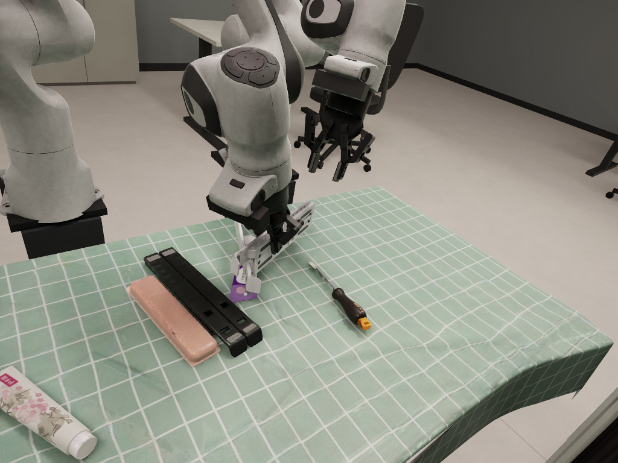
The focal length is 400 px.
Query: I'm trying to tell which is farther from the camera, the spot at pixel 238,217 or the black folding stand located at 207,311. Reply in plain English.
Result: Probably the black folding stand located at 207,311.
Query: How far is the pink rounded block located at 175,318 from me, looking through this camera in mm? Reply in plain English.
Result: 630mm or so.
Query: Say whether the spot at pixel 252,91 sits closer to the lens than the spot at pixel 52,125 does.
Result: Yep
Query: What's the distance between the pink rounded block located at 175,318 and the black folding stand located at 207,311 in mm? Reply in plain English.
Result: Approximately 52mm.
